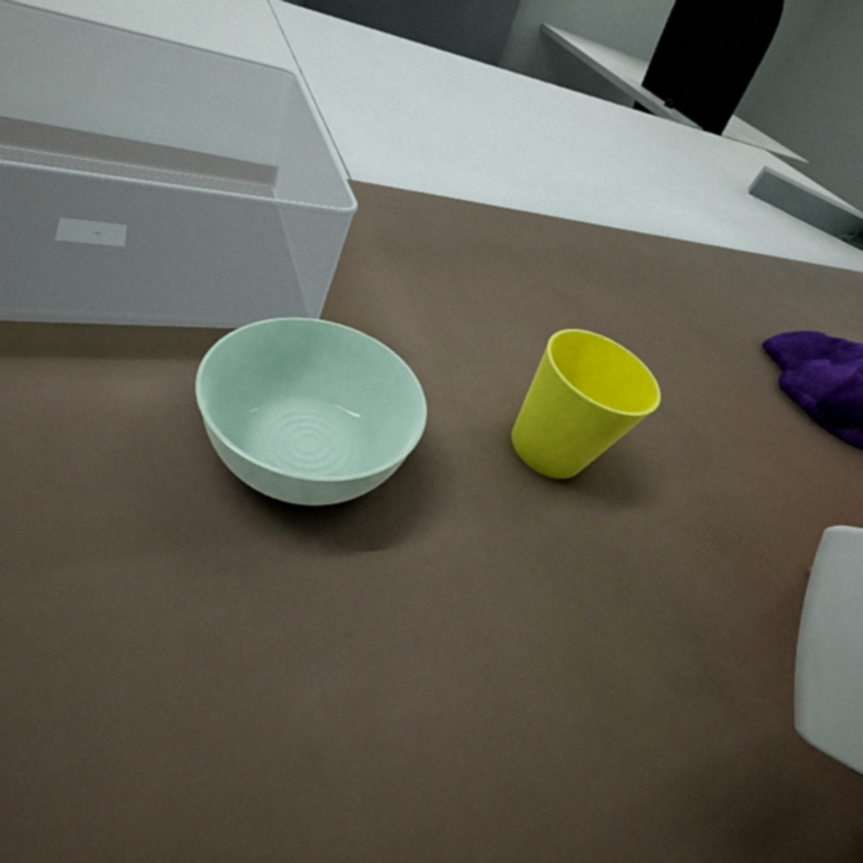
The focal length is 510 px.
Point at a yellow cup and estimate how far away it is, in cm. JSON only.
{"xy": [564, 426], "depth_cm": 31.4}
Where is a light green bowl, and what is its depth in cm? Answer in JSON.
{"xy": [298, 389], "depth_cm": 32.4}
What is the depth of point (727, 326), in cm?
62.4
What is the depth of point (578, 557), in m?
0.316
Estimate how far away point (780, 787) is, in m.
0.258
